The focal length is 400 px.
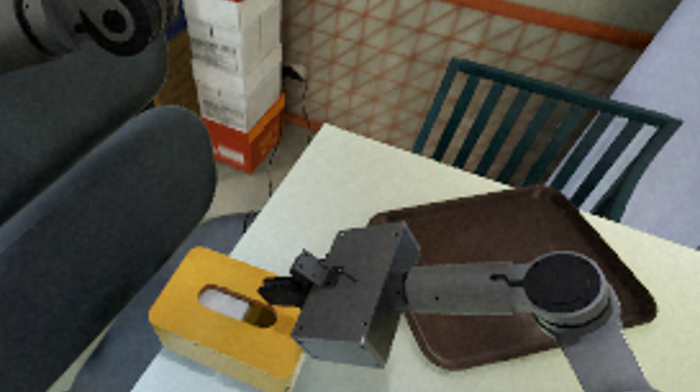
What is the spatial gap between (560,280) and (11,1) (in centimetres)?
52.5

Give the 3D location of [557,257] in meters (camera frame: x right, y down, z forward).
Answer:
(0.146, 0.050, 0.322)

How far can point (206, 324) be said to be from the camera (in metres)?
0.49

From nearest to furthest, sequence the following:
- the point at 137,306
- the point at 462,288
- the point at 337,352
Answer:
the point at 462,288 → the point at 337,352 → the point at 137,306

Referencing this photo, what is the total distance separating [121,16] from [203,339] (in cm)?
36.7

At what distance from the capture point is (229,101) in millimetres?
1555

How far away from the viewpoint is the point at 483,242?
785 millimetres

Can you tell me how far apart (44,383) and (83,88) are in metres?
0.56

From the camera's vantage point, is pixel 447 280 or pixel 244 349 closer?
pixel 447 280

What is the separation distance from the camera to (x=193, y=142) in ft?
2.86

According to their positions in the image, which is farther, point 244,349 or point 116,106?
point 116,106

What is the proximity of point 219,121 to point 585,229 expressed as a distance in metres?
1.33

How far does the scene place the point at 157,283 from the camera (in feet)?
2.96

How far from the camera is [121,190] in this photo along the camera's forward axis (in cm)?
70.8

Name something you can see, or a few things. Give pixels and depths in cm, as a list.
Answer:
- yellow tissue box [278, 390]: 50.5 cm
- orange red paper carton [224, 149]: 177.6 cm
- white paper carton [226, 21]: 133.9 cm

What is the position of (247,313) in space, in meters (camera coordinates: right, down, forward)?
(-0.151, 0.171, 0.537)

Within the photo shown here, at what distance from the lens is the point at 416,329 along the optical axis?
0.62 metres

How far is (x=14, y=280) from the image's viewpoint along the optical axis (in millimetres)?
547
